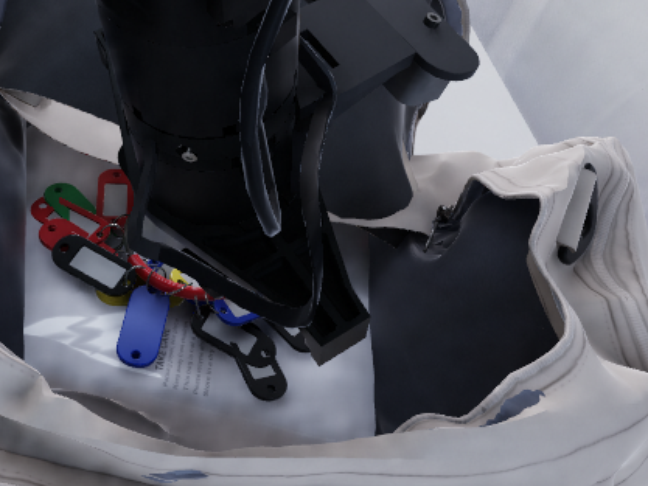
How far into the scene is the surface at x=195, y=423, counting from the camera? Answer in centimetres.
That's 38 centimetres.
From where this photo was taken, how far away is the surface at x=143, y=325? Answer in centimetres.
I'd say 39 centimetres.
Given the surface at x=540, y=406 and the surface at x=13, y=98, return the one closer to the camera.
The nearer one is the surface at x=540, y=406.
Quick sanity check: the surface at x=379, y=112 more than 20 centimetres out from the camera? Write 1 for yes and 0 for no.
1
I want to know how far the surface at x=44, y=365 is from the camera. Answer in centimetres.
I'd estimate 36 centimetres.
